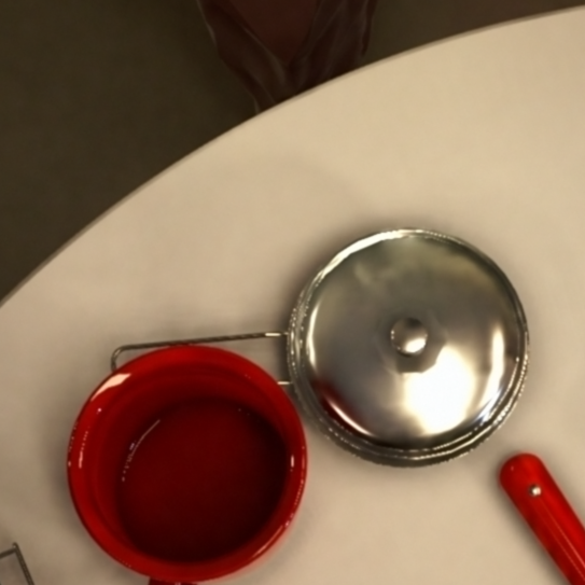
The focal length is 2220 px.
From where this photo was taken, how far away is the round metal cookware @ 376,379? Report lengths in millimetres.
~891 mm

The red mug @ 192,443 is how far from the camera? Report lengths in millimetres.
~922 mm

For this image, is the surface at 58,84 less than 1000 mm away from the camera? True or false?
false

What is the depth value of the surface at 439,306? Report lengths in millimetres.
~895 mm

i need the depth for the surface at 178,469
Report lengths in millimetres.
~920 mm

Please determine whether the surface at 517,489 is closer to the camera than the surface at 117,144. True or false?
true

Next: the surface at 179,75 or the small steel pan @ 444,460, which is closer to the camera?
the small steel pan @ 444,460

